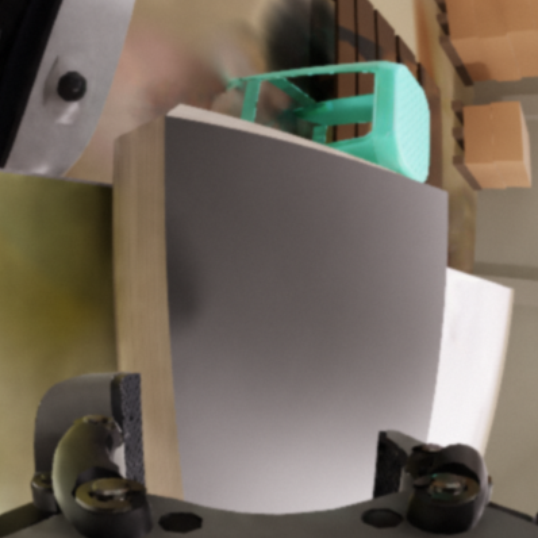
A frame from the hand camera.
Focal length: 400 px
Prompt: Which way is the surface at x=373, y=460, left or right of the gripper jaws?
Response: right

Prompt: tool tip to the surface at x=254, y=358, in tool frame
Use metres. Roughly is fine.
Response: left: 0.00 m, up: 0.03 m, forward: 0.01 m

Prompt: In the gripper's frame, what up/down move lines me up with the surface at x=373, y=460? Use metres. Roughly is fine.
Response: down: 0.04 m

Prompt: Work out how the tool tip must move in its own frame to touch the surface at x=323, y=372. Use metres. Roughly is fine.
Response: right: 0.03 m, up: 0.02 m, forward: 0.04 m

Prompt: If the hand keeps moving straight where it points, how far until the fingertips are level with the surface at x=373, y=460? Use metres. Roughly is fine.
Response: about 0.10 m

